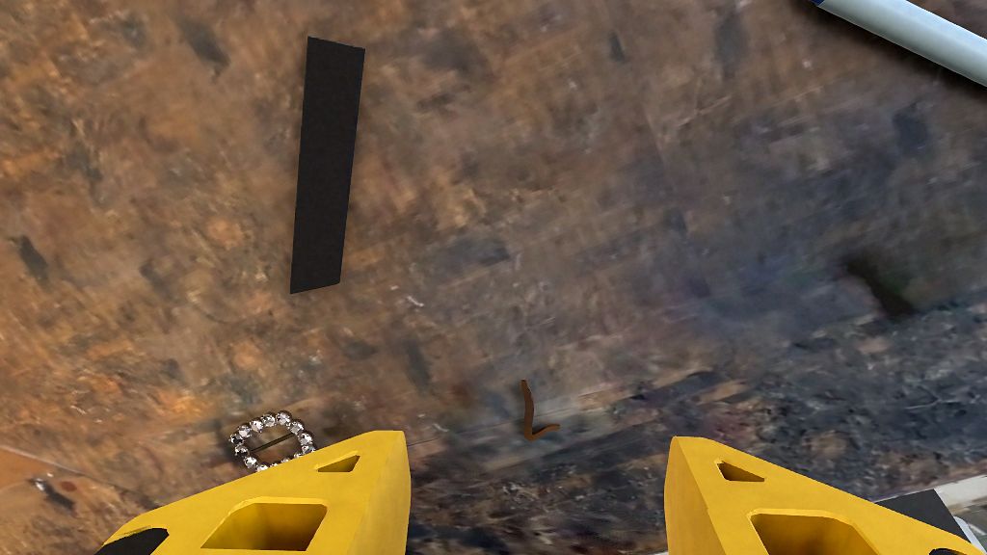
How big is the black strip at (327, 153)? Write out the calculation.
True size ≈ 7.7 cm
Edges: (317, 289), (336, 41)
Apparent size = √((336 - 317)² + (289 - 41)²) = 249 px
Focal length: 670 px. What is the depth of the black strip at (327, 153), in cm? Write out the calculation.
Distance = focal length × true size / apparent size = 670 × 7.7 / 249 = 20.7 cm
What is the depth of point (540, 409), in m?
0.232
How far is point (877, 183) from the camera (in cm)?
18.7
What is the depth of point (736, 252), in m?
0.200
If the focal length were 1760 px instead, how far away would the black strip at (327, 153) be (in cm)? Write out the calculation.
Distance = focal length × true size / apparent size = 1760 × 7.7 / 249 = 54.4 cm
